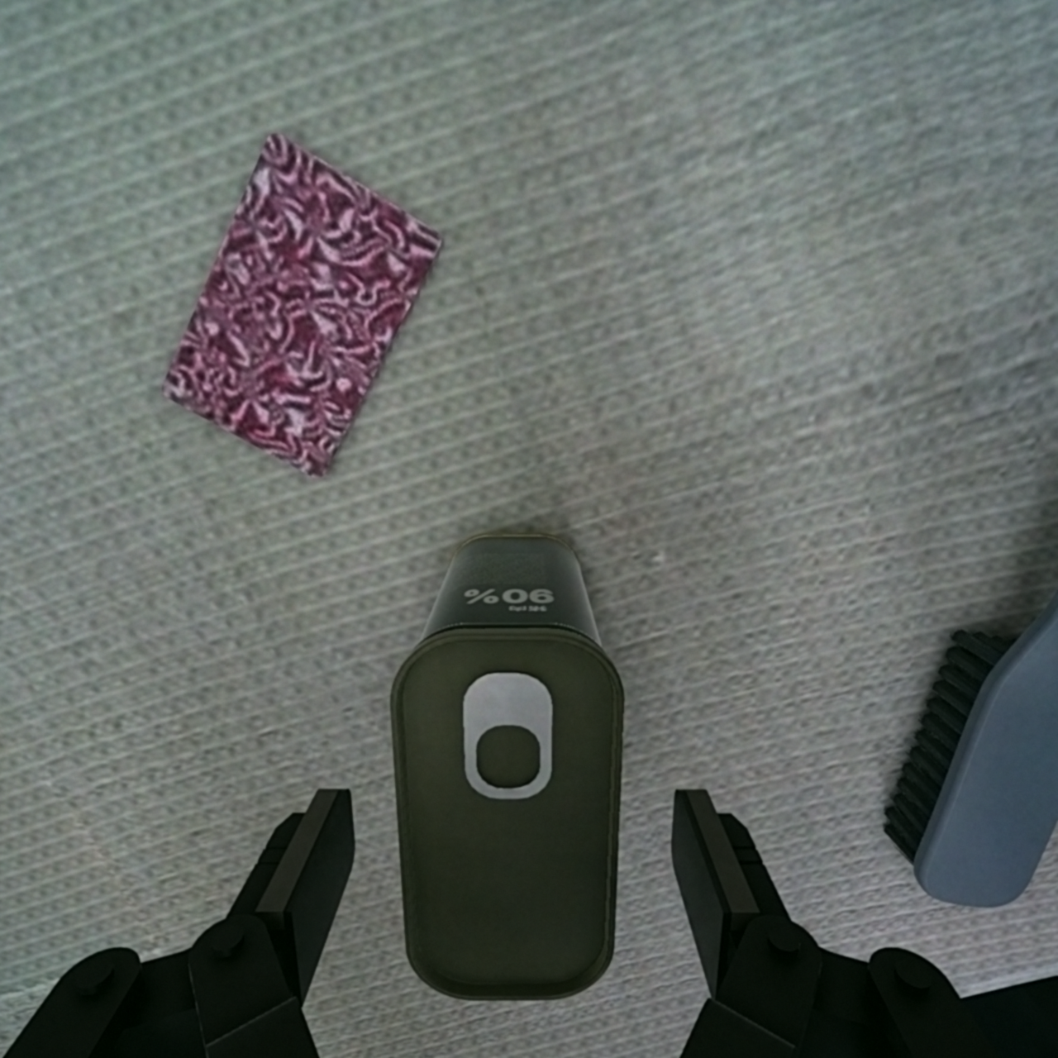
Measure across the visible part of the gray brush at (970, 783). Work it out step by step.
Real size ≈ 9.7 cm
Endpoints: (970, 633), (970, 906)
Size in pixels = 906 − 633 = 273 px
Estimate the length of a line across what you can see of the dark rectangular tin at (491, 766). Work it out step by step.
Real size ≈ 5.1 cm
Endpoints: (393, 766), (622, 766)
Size in pixels = 622 − 393 = 229 px
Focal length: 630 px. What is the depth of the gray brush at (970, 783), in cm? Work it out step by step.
Depth = focal length × real size ÷ size in pixels = 630 × 9.7 ÷ 273 = 22.4 cm
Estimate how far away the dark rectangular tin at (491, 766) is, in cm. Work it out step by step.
Depth = focal length × real size ÷ size in pixels = 630 × 5.1 ÷ 229 = 14.0 cm
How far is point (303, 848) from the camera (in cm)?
12.8
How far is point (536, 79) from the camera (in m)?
0.185
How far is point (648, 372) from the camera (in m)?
0.207
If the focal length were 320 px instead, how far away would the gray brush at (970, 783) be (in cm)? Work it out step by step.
Depth = focal length × real size ÷ size in pixels = 320 × 9.7 ÷ 273 = 11.4 cm
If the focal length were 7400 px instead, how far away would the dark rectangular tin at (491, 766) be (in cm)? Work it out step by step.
Depth = focal length × real size ÷ size in pixels = 7400 × 5.1 ÷ 229 = 164.8 cm
